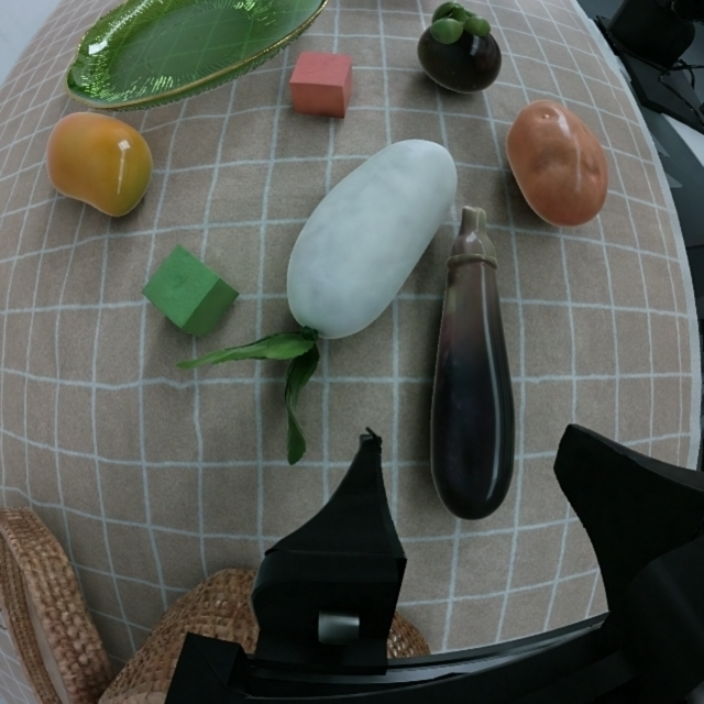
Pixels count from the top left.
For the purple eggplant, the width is 37 mm.
